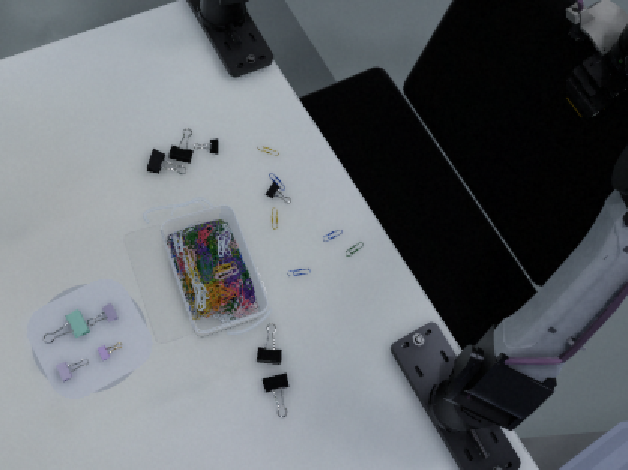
Input: How far does the camera sit from the mint green binder clip located at (83, 328)? Answer in centimeters. Number only.
Output: 67.9
Input: How far does the camera sit from the spot at pixel (495, 446)? Answer in centimeters. Number only.
Output: 73.0
Input: How far does the camera sit from the black binder clip located at (272, 355)? Answer in centimeters. Number only.
Output: 71.7
